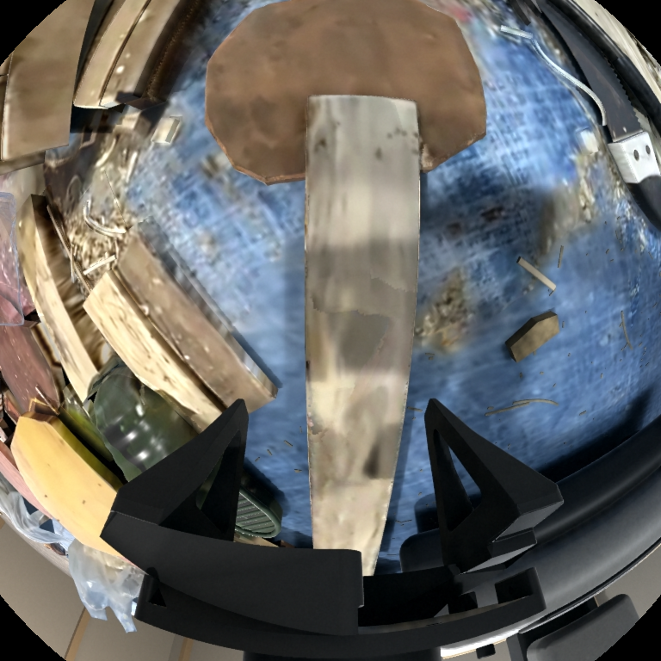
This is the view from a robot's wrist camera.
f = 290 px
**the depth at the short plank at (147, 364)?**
It's 21.7 cm away.

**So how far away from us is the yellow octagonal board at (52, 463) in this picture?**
Maybe 19.4 cm.

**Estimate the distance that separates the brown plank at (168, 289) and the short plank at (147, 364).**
Roughly 7.2 cm in a straight line.

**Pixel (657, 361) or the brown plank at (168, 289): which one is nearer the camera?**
The nearer one is the brown plank at (168, 289).

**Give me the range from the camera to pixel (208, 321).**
20.9 cm, roughly.

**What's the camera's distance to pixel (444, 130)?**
Estimated at 14.2 cm.

